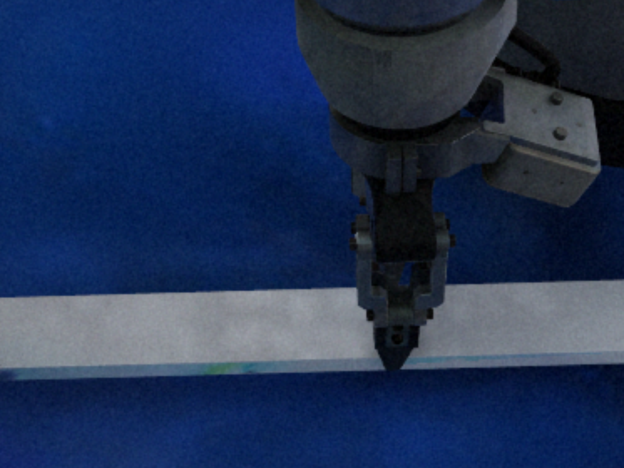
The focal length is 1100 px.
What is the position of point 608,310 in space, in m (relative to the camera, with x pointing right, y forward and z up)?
(0.149, 0.552, -0.038)

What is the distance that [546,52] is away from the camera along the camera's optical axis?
452mm

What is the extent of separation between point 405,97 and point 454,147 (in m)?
0.04

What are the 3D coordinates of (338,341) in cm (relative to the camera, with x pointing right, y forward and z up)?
(1.3, 54.3, -5.3)

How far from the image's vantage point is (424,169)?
0.43 m

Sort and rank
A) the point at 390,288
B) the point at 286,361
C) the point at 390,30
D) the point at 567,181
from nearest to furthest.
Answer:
the point at 390,30 → the point at 567,181 → the point at 390,288 → the point at 286,361

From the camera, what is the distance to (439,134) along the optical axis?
1.385ft

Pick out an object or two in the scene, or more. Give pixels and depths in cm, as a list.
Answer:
- white metal strip (101, 330): 55.2 cm

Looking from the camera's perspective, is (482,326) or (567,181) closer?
(567,181)

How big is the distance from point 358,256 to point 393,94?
83 millimetres

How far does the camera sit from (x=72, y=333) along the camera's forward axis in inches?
21.69

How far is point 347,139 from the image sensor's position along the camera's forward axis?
42.9cm

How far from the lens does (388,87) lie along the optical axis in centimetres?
38.3

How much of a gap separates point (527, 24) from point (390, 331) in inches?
7.69

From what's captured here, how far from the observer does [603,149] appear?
0.61 m

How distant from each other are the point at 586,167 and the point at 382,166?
0.08 m

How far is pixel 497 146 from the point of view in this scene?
427 millimetres

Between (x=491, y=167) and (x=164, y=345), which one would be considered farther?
(x=164, y=345)
